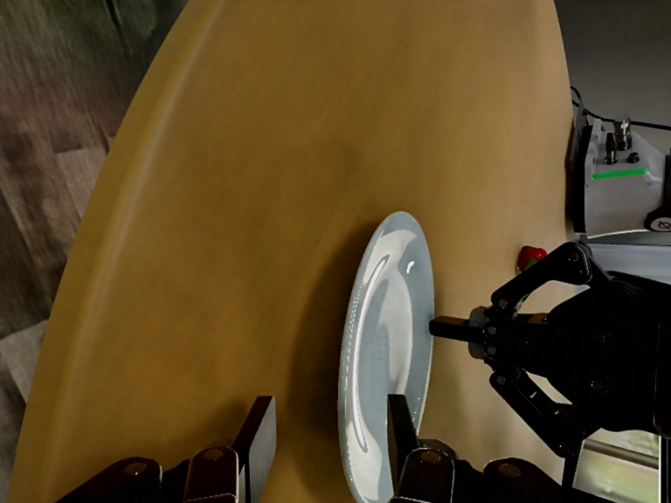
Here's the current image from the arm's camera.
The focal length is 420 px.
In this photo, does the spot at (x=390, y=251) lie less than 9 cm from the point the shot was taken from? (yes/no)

No.

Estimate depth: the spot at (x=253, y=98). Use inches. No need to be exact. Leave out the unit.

6

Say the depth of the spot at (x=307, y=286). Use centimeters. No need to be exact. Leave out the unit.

20

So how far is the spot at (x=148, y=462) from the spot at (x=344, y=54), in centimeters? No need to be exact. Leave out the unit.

19

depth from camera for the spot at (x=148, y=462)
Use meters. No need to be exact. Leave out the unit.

0.11

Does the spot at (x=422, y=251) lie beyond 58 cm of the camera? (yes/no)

No.

